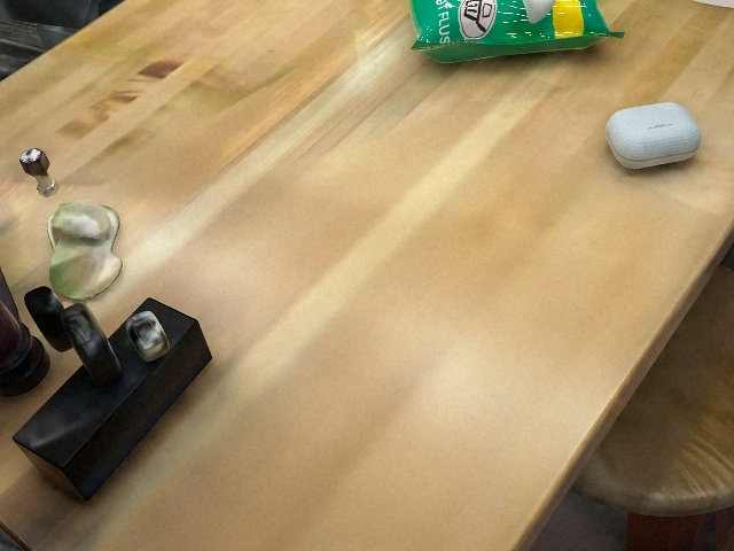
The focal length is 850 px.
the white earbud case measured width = 0.062 m
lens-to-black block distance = 0.469 m
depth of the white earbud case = 0.604 m
